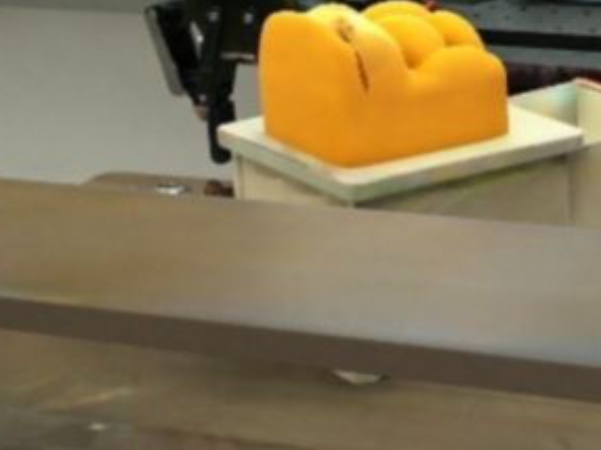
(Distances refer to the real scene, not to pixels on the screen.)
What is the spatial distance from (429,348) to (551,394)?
52 mm

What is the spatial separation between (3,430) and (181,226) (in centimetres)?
18.3

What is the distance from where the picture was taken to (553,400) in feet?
3.691

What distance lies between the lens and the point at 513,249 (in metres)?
0.959

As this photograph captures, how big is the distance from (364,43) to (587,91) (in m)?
0.237

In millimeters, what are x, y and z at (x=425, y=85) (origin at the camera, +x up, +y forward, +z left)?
(73, 1158, -65)

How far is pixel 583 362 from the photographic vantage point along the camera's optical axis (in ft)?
2.735

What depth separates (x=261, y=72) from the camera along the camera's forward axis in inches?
47.60

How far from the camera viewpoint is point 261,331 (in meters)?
0.893

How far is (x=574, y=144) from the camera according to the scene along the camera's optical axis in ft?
3.907

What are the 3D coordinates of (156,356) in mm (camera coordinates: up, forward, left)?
(-72, 1221, 79)

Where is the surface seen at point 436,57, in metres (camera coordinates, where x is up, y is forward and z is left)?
(0.088, 1.167, -0.071)

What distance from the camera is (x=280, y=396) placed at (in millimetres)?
1154

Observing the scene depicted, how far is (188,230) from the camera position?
3.331ft

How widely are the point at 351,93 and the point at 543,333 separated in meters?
0.303

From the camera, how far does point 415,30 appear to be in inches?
46.16
